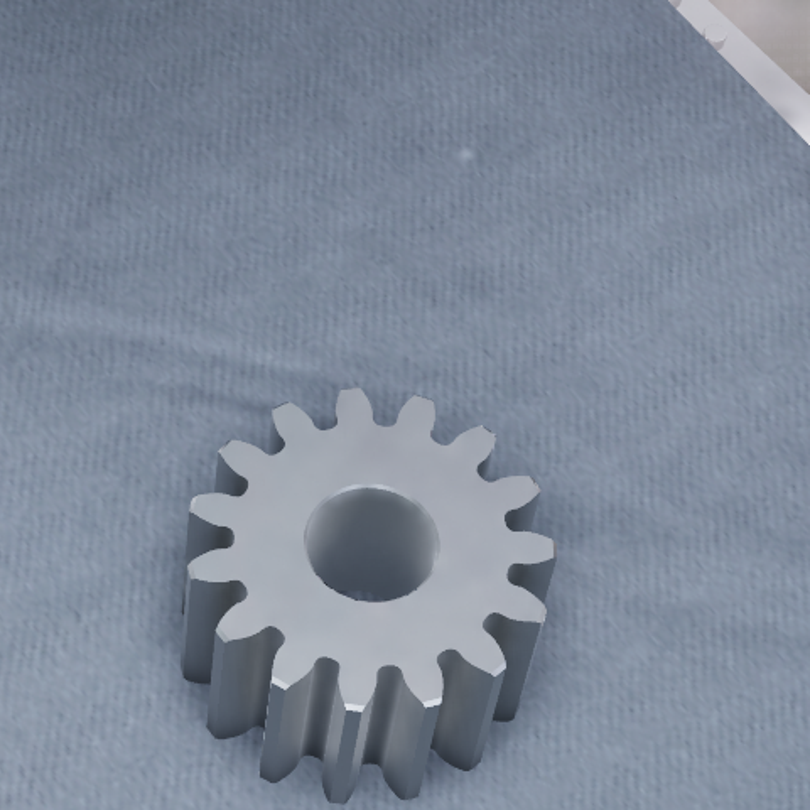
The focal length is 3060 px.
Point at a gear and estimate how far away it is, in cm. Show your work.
Position in the image: (324, 647)
Endpoints: (342, 804), (385, 427)
Apparent size = √((385 - 342)² + (804 - 427)²) = 379 px
True size ≈ 4.4 cm
Distance = focal length × true size / apparent size = 3060 × 4.4 / 379 = 35.5 cm
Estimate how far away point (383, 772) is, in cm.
36.1
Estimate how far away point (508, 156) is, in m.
0.41
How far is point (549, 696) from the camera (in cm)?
36.8
